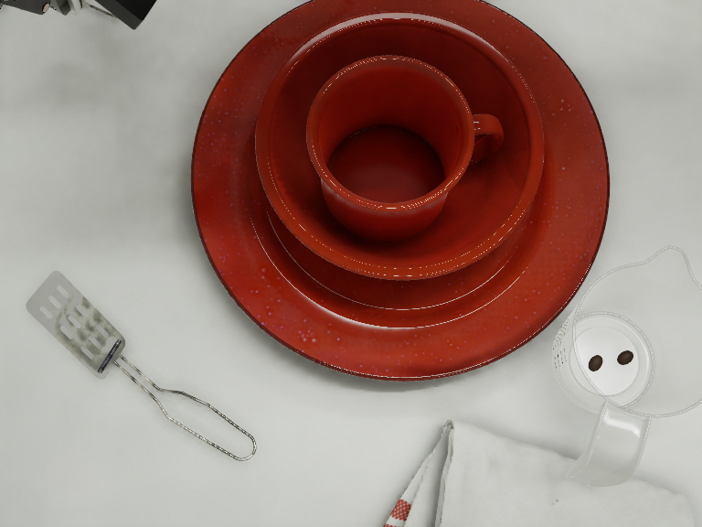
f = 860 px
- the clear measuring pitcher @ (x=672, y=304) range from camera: 49.6cm
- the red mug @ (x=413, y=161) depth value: 54.8cm
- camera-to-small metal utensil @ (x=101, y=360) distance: 53.4cm
